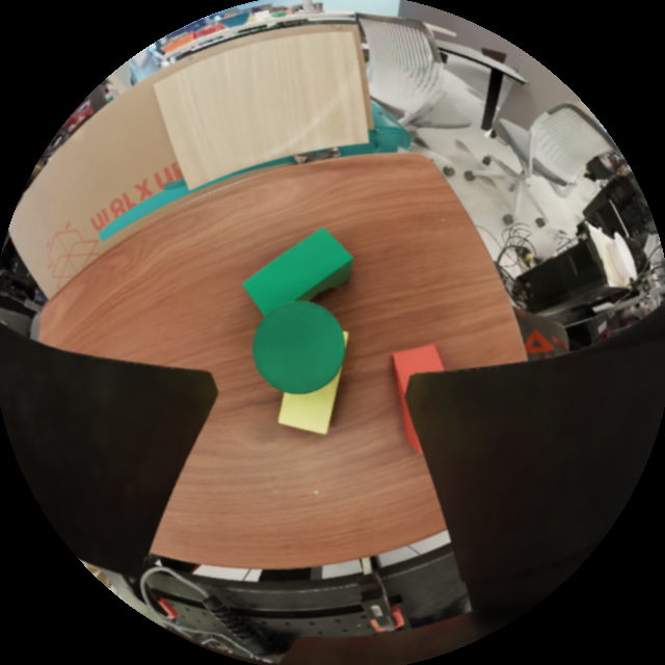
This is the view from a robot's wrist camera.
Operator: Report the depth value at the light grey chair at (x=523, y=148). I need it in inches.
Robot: 25.4
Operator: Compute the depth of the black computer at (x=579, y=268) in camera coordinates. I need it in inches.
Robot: 20.6
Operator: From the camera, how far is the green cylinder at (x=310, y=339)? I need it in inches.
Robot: 2.8
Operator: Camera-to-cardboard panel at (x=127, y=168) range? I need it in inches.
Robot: 5.9
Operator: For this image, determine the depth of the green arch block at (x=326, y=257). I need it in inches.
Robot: 5.1
